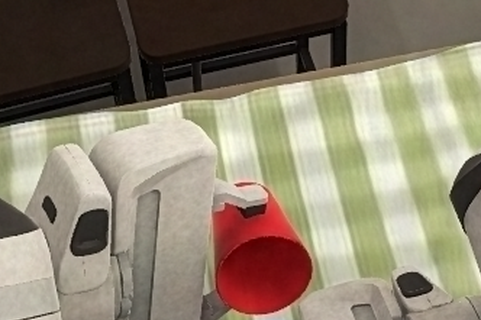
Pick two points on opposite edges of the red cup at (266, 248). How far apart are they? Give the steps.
Real size ≈ 6.3 cm
Edge pixels: (216, 279), (295, 231)
Size in the image = √((295 - 216)² + (279 - 231)²) = 92 px
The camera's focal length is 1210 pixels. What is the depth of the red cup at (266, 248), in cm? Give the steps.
Depth = focal length × real size / size in the image = 1210 × 6.3 / 92 = 82.9 cm
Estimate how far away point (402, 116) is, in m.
1.21
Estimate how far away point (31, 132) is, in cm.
121.0
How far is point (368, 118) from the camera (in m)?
1.21
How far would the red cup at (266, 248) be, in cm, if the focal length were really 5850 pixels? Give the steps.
Depth = focal length × real size / size in the image = 5850 × 6.3 / 92 = 400.6 cm
